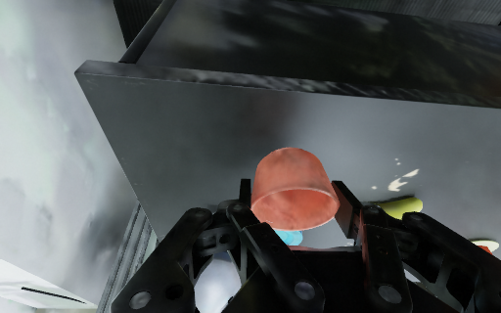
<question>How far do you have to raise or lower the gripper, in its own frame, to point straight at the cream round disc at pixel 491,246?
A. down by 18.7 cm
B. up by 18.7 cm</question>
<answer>A</answer>
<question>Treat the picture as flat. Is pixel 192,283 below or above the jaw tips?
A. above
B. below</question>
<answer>B</answer>
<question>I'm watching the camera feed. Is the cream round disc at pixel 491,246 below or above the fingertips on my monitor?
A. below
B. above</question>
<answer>A</answer>
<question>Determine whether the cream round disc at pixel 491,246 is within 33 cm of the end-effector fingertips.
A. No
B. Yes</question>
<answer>A</answer>
